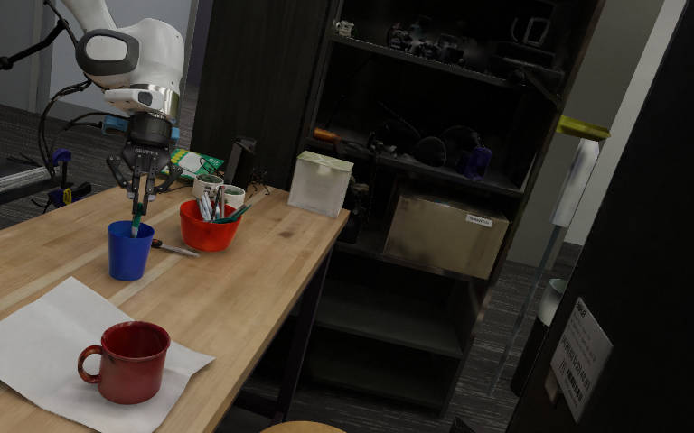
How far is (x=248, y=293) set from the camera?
3.483ft

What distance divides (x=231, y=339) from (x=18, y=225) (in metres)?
0.552

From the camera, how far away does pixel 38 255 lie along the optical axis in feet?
3.273

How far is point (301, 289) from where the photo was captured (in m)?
1.177

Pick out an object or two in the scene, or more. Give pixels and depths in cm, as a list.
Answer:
- carton (470, 243): 210.4 cm
- dark red mug (145, 346): 76.0 cm
- blue plastic cup (124, 251): 95.9 cm
- black speaker (237, 179): 148.3 cm
- red cup (216, 236): 115.9 cm
- white box (321, 187): 158.5 cm

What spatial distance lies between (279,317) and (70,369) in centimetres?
37.8

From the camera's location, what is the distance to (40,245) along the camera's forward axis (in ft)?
3.388

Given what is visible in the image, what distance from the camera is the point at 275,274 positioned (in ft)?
3.827

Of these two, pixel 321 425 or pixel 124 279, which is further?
pixel 321 425

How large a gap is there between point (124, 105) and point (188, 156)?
2.560 ft

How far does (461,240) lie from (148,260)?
4.385ft

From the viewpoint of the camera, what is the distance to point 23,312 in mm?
782

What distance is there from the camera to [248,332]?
936 millimetres

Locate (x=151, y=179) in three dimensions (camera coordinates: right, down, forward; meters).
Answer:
(-0.348, -0.065, 0.935)

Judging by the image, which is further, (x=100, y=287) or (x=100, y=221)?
(x=100, y=221)

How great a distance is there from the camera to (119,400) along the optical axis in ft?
2.281

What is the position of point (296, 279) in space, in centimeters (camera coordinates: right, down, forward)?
(-11.2, 14.0, 117.2)

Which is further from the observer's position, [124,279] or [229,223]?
[229,223]
